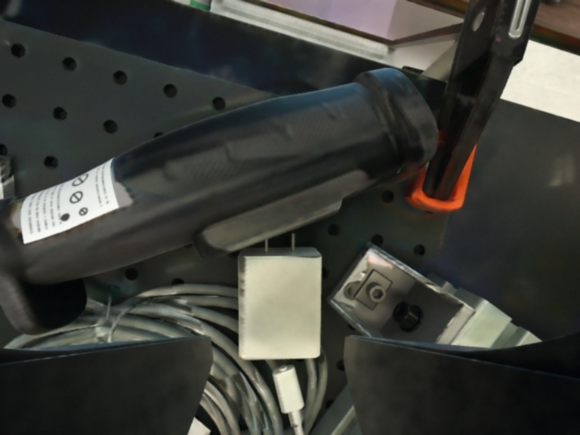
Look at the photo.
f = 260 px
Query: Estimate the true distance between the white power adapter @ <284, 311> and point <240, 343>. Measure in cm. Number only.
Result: 2.4
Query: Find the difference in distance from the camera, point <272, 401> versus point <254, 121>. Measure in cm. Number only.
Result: 3.2
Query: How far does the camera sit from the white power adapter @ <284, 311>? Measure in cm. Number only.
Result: 11.6
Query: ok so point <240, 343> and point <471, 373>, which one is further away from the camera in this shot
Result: point <240, 343>
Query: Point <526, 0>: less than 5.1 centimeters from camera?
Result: nope
